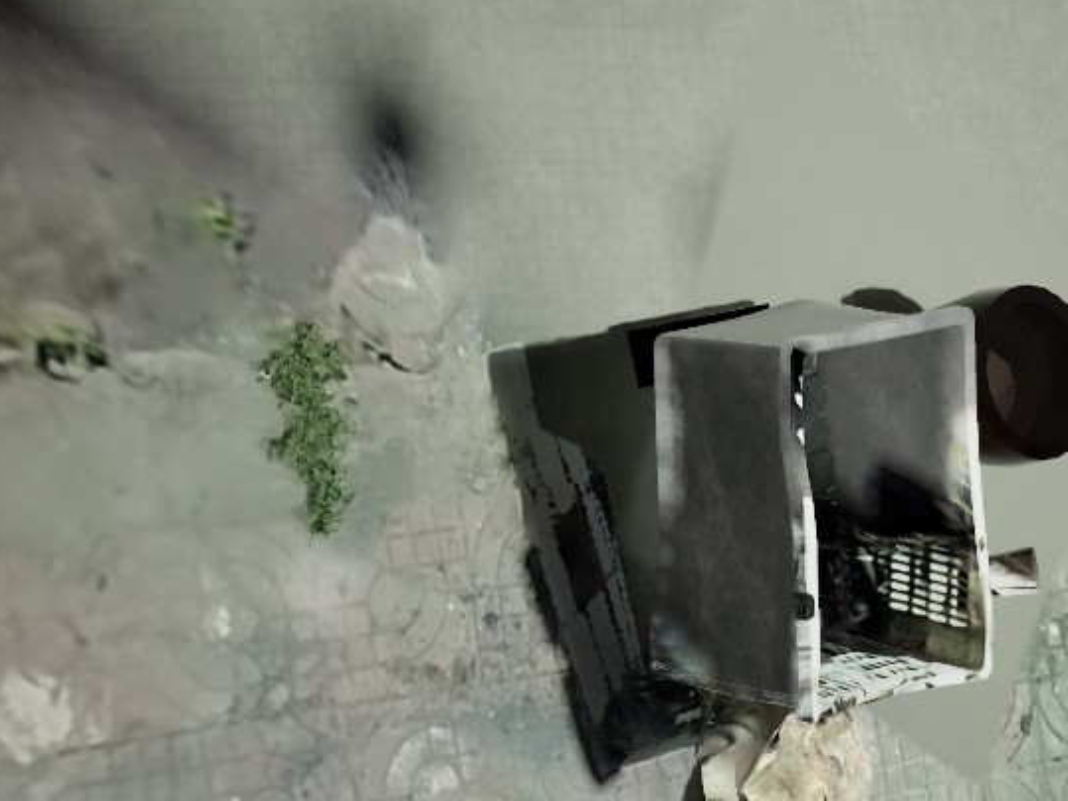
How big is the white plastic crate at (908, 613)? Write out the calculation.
Physical size ~ 57.6 cm
Edge pixels: (821, 301), (821, 717)
Size in the image = 717 - 301 = 416 px
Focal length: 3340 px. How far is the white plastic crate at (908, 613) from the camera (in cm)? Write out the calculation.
Depth = focal length * physical size / size in the image = 3340 * 57.6 / 416 = 462.5 cm
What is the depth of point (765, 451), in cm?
434.8
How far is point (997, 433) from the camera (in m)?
4.649
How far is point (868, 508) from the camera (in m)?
4.648
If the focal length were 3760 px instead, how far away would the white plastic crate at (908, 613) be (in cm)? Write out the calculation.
Depth = focal length * physical size / size in the image = 3760 * 57.6 / 416 = 520.6 cm
